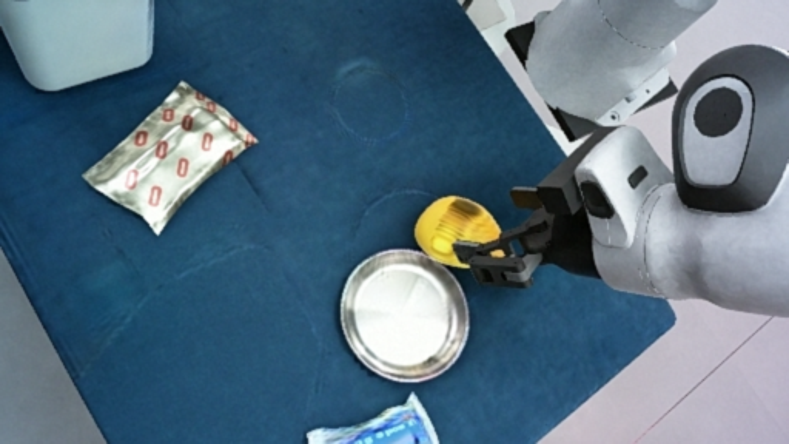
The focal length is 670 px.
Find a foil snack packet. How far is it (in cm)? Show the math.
Pixel: (187, 153)
Endpoints: (121, 204), (224, 108)
Apparent size = √((224 - 121)² + (204 - 108)²) = 141 px
Real size ≈ 14.9 cm
Distance = focal length × real size / apparent size = 670 × 14.9 / 141 = 70.8 cm
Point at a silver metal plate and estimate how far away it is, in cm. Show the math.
Pixel: (395, 341)
Endpoints: (356, 266), (453, 363)
Apparent size = √((453 - 356)² + (363 - 266)²) = 137 px
Real size ≈ 14.2 cm
Distance = focal length × real size / apparent size = 670 × 14.2 / 137 = 69.4 cm
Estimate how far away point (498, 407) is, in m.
0.71
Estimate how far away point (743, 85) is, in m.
0.42
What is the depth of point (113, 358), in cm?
61.5
